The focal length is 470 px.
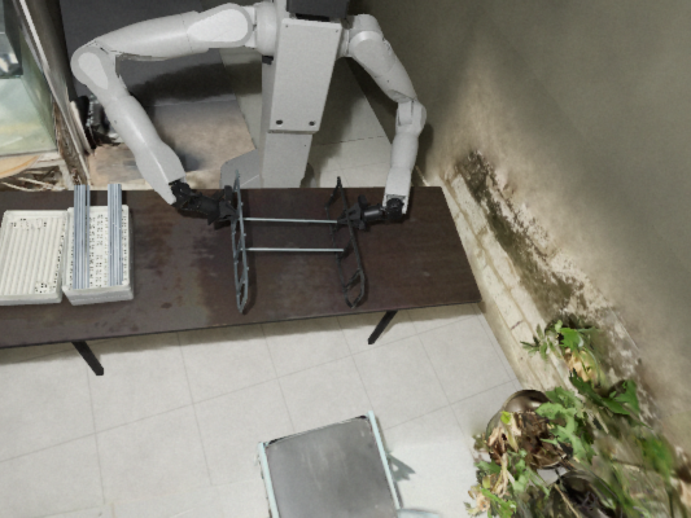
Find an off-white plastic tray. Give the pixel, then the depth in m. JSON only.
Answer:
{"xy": [92, 290], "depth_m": 1.438}

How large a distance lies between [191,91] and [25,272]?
1715mm

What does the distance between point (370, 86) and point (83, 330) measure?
259.6 centimetres

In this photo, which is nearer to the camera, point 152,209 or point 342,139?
point 152,209

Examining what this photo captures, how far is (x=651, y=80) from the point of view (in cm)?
155.7

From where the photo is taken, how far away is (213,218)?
5.054 feet

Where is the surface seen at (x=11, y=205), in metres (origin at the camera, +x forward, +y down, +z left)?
(1.618, -0.186, 1.152)

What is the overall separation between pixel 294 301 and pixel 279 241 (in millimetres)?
256

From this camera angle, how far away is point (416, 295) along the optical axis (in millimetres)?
1786

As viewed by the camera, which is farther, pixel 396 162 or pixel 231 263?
pixel 396 162

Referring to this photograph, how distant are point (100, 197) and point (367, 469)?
55.54 inches

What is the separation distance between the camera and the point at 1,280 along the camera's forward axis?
1.428 meters

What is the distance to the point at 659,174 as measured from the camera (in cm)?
159.6

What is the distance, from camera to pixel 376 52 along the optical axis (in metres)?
1.572

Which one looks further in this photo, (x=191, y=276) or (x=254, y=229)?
(x=254, y=229)

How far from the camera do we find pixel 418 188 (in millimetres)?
2080

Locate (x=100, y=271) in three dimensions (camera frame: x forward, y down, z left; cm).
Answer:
(152.7, 4.0, 79.8)

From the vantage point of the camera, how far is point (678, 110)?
1.498 m
